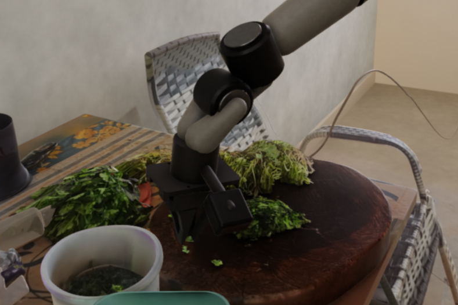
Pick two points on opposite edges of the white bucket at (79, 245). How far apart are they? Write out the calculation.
True size ≈ 14.8 cm
Edges: (41, 278), (162, 250)
Size in the image = sqrt((162 - 41)^2 + (278 - 250)^2) = 124 px
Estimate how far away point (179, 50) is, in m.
1.523
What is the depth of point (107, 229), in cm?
74.5
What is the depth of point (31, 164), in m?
1.117
